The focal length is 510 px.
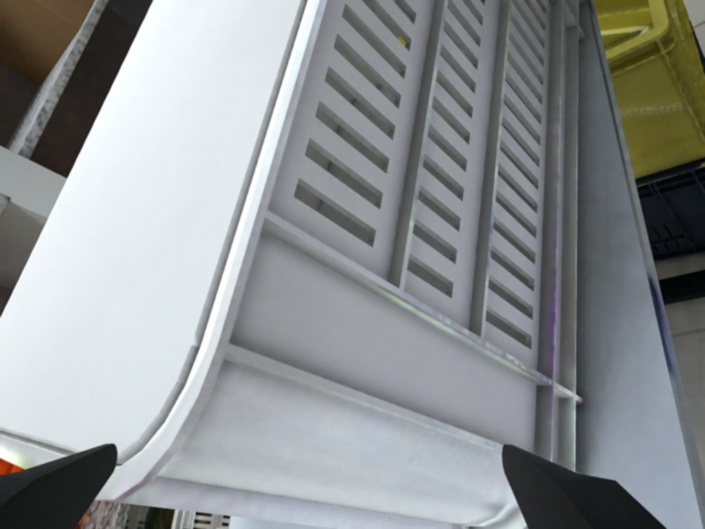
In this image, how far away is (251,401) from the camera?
6.96 inches

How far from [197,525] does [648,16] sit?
65.93 inches

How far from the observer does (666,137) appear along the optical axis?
808 millimetres

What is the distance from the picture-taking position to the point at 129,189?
303 millimetres

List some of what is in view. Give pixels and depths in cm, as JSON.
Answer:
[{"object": "empty white crate", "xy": [408, 419], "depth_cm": 22.2}]

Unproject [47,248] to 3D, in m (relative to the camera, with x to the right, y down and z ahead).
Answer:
(-0.245, -0.013, 0.406)

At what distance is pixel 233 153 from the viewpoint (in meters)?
0.210

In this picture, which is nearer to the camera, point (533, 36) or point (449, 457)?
point (449, 457)

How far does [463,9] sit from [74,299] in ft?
0.993

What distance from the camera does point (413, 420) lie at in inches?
8.72

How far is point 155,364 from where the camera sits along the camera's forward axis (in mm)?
179

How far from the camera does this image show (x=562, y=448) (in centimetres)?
33.1

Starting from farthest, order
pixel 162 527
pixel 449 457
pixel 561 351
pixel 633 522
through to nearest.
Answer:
pixel 162 527 → pixel 561 351 → pixel 449 457 → pixel 633 522

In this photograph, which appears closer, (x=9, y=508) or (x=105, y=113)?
(x=9, y=508)

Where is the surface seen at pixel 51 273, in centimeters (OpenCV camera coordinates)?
(-21.3, 0.6, 35.8)

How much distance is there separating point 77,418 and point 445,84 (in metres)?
0.264

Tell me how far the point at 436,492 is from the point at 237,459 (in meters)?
0.119

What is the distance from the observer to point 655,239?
1.066 meters
